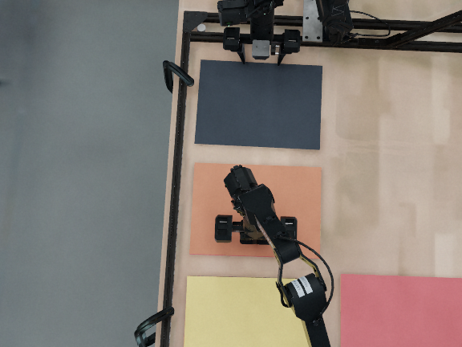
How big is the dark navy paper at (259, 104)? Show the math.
Actual size ≈ 30.3 cm
Endpoints: (197, 101), (320, 107)
Size in pixels = √((320 − 197)² + (107 − 101)²) = 123 px
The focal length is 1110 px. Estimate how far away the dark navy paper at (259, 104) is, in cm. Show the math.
Distance from the camera = focal length × actual size / size in pixels = 1110 × 30.3 / 123 = 273.4 cm
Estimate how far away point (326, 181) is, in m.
2.664
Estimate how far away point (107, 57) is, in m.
3.658
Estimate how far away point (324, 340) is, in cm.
227.3
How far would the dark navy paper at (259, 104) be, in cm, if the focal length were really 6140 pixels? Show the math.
Distance from the camera = focal length × actual size / size in pixels = 6140 × 30.3 / 123 = 1512.5 cm
